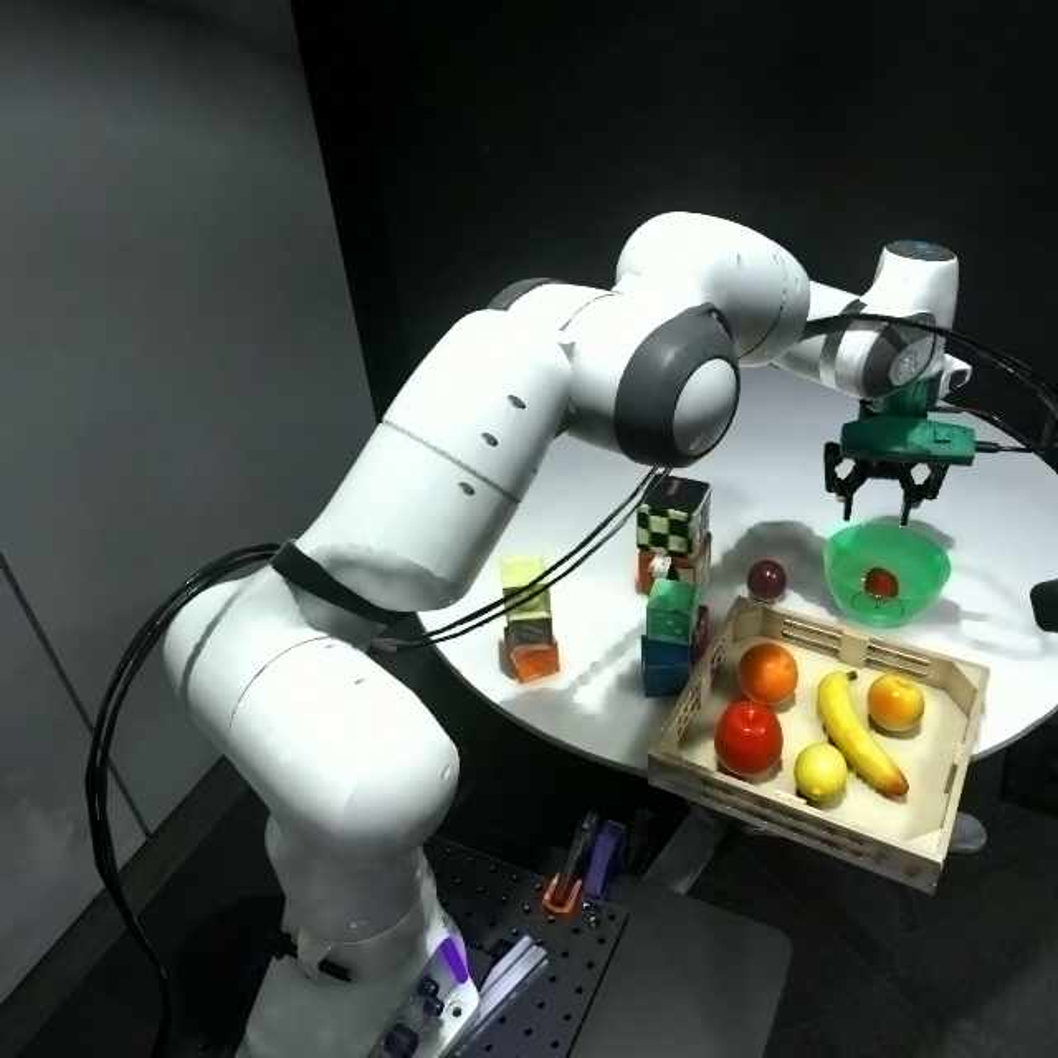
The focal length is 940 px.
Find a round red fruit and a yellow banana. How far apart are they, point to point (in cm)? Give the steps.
Round red fruit: at (746, 743), depth ≈ 100.2 cm
Yellow banana: at (853, 739), depth ≈ 102.4 cm
Offset across the image ≈ 12.2 cm
Depth offset = 102.4 − 100.2 = 2.2 cm
Distance = √(offset across the image² + depth offset²) = √(12.2² + 2.2²) = 12.4 cm
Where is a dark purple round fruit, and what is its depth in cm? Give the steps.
Pixel: (767, 586)
Edges: (745, 581), (786, 581)
Size in the image = 786 − 745 = 41 px
Actual size ≈ 5.2 cm
Depth = focal length × actual size / size in the image = 940 × 5.2 / 41 = 119.2 cm
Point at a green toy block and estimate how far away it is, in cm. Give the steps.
Pixel: (667, 605)
Edges: (667, 641), (676, 580)
Size in the image = √((676 − 667)² + (641 − 580)²) = 62 px
Actual size ≈ 7.5 cm
Depth = focal length × actual size / size in the image = 940 × 7.5 / 62 = 113.7 cm
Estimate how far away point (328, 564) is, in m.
0.60
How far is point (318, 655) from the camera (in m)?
0.60
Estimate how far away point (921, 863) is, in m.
0.90
